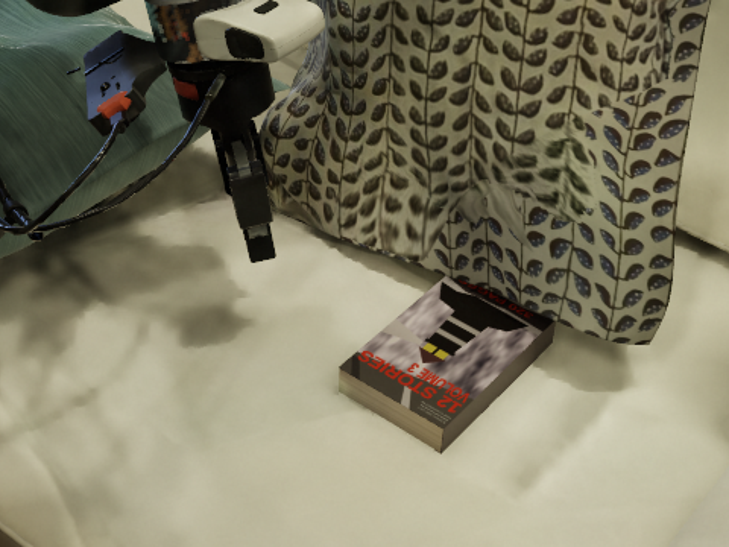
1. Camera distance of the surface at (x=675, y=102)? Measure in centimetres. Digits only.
106.6
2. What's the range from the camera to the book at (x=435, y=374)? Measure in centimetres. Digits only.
111.3
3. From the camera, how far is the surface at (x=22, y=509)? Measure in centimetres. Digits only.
105.0
